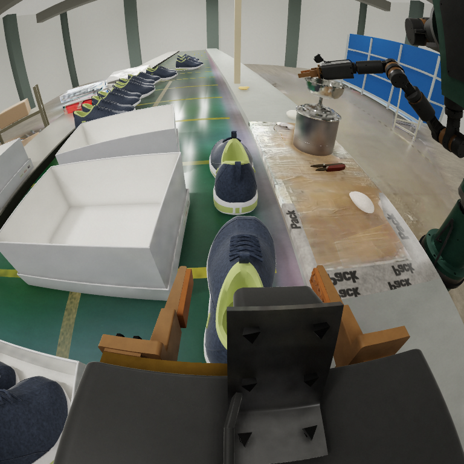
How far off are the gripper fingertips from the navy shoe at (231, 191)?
It measures 29.6 centimeters.
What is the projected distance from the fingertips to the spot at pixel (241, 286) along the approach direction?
About 8.7 centimeters.
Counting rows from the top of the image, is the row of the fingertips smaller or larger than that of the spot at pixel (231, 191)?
The row number is larger for the fingertips.
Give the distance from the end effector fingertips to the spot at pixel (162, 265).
19.3 centimeters away.
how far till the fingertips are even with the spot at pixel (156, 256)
11.3 centimeters or so.
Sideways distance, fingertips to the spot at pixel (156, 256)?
Close to 10.3 centimeters to the left.
